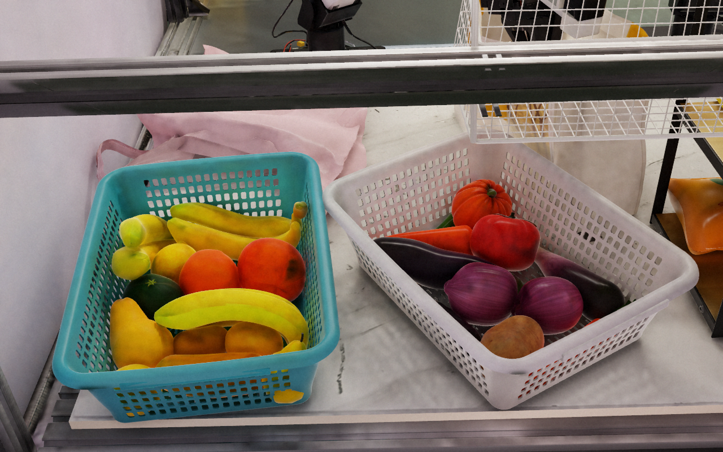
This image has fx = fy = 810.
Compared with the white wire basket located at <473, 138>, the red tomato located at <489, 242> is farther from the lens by 31.2 cm.
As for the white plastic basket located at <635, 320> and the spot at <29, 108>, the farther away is the white plastic basket located at <635, 320>.
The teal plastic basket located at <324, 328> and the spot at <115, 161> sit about 58.2 cm from each other.
